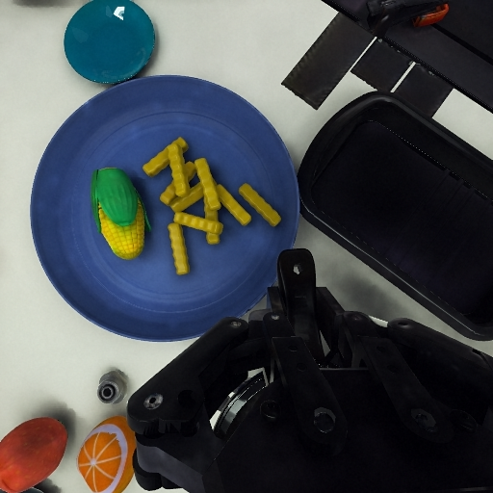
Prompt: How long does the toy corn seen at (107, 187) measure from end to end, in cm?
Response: 8.5cm

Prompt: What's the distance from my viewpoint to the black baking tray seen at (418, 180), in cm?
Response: 27.6cm

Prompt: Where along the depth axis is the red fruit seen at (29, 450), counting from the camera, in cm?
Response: 22.2cm

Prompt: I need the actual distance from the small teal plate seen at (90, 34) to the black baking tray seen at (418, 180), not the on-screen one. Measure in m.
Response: 0.392m

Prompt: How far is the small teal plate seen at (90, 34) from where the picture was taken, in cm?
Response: 29.2cm

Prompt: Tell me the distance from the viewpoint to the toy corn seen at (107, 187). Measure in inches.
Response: 9.1in

